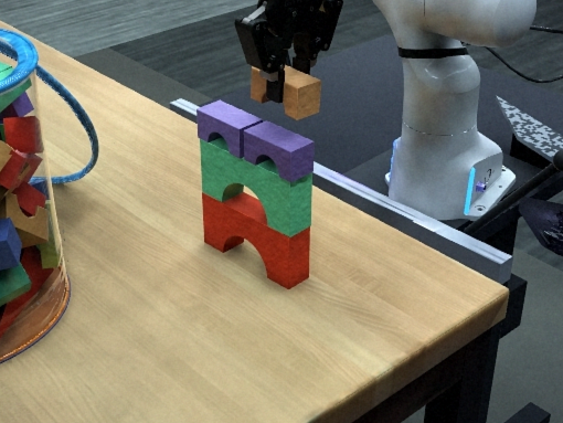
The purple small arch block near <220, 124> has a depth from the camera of 1.07 m.
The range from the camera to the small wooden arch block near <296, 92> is 1.00 m.
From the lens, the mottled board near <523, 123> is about 1.59 m away.
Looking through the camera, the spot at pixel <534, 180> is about 1.24 m away.
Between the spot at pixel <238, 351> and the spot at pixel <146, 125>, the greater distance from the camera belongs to the spot at pixel <146, 125>.
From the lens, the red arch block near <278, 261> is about 1.10 m away.
